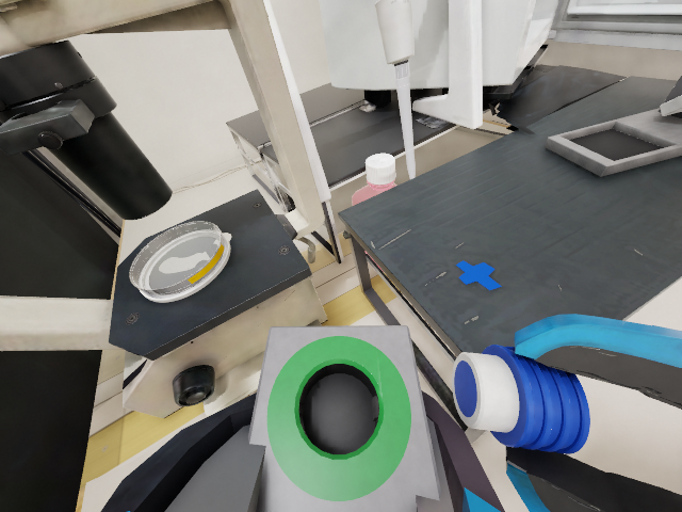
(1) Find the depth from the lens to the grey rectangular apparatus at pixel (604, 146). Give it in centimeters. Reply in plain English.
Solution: Approximately 31.2cm.
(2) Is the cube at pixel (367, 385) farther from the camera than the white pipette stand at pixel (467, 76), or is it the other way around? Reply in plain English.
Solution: Looks like the white pipette stand.
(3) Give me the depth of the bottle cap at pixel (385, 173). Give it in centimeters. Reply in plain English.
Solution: The depth is 33.8cm.
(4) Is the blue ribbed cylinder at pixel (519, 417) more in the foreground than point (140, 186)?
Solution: Yes.
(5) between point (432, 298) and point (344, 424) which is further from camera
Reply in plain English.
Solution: Point (432, 298) is the more distant one.
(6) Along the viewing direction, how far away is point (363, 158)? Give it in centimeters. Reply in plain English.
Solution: Point (363, 158) sits about 40.7cm away.
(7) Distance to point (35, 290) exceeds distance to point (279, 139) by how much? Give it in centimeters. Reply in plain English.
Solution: Point (35, 290) is farther by 25.9cm.
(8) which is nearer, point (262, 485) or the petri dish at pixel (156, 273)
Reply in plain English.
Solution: Point (262, 485) is nearer.
